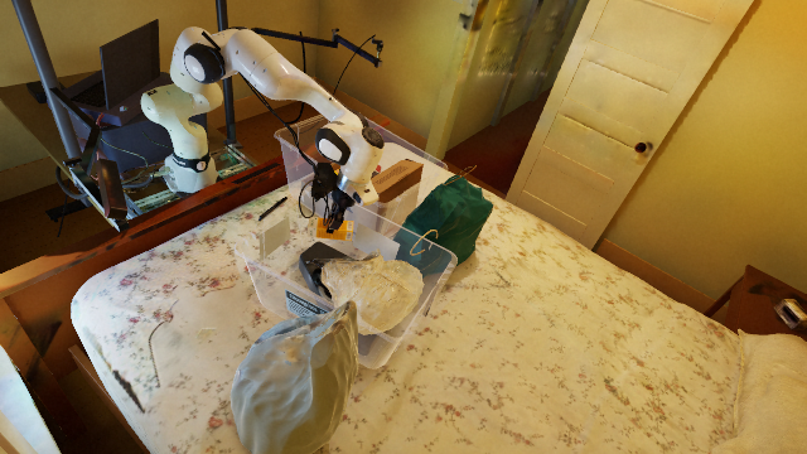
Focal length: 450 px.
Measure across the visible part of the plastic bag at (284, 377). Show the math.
Real size ≈ 29.2 cm
Opposite edges: (234, 377), (355, 377)
Size in pixels = 355 − 234 = 121 px
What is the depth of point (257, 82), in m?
1.147
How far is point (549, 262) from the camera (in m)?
1.745
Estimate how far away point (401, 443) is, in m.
1.140
